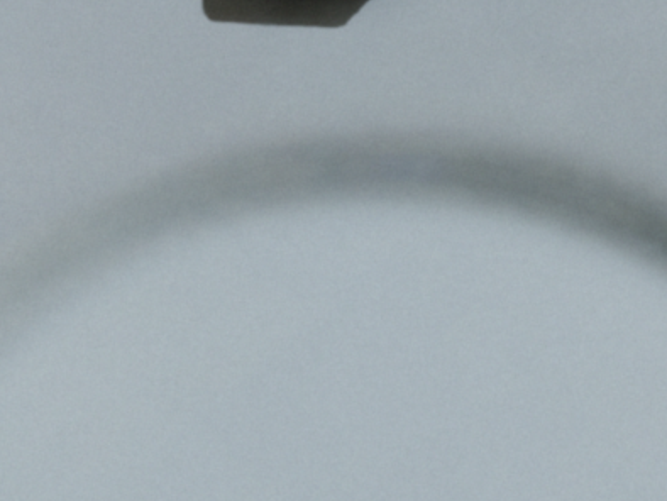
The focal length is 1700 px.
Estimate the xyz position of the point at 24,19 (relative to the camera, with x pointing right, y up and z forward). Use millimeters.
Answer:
(-42, 31, 230)

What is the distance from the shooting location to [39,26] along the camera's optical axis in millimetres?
230

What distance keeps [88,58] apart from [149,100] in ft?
0.033

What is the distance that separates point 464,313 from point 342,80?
0.037 metres

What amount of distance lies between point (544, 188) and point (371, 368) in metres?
0.036

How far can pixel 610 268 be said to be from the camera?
0.235 m

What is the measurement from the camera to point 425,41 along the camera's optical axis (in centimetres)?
23.8

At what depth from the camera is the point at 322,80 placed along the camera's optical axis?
0.235 m

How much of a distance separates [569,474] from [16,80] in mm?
90

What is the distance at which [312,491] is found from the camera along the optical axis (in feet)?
0.704

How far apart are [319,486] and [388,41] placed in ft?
0.210

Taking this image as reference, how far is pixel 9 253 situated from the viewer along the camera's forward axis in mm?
221

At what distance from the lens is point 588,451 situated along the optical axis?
0.724ft

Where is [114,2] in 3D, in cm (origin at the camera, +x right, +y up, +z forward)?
(-3.0, 3.4, 23.3)

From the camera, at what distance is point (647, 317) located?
0.231 m

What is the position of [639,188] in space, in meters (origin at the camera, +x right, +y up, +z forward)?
(0.042, 0.009, 0.234)

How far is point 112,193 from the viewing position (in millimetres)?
227
